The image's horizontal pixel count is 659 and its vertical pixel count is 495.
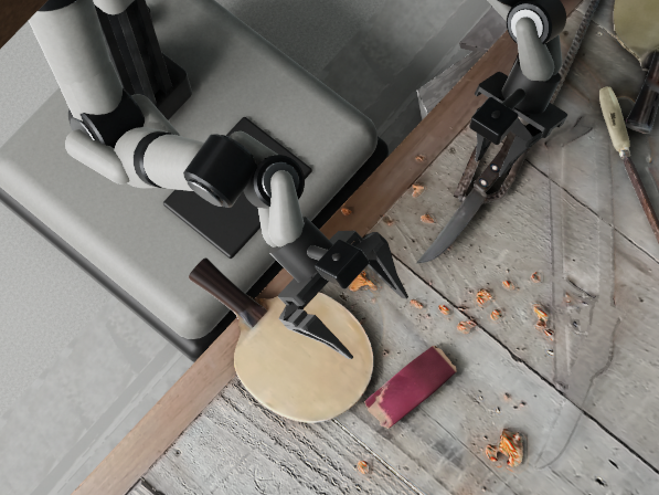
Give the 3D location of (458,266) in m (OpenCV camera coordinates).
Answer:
(0.156, 0.023, 2.535)

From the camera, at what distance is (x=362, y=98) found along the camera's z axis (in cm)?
364.4

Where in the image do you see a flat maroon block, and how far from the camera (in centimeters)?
[384,407], 247.0 centimeters

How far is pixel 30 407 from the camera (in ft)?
11.430

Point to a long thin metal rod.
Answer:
(594,6)

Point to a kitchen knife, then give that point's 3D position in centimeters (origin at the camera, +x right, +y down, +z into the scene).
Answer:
(457, 220), at (15.5, -3.3, 254.1)

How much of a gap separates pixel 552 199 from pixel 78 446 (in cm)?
119.3

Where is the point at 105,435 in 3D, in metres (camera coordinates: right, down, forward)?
(-0.370, 0.310, 3.458)

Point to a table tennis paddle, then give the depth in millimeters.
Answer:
[654,17], 2624 millimeters

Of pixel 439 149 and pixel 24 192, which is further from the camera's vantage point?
pixel 24 192

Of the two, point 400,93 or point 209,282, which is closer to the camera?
point 209,282

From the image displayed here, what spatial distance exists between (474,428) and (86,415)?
1160 millimetres

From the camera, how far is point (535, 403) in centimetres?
247.1

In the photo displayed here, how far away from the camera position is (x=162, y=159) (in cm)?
233.1

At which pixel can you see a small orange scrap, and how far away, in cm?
[508, 440], 244.6 cm

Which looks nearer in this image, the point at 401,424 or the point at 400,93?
the point at 401,424

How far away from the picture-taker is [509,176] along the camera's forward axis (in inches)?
100.83

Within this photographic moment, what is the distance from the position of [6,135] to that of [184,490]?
135.3 cm

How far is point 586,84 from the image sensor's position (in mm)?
2609

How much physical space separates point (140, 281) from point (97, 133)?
0.907 m

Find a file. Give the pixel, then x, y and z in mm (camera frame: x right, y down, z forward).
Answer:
(610, 103), at (347, -177, 2574)

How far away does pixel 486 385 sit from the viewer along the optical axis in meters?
2.483

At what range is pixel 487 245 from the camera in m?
2.542
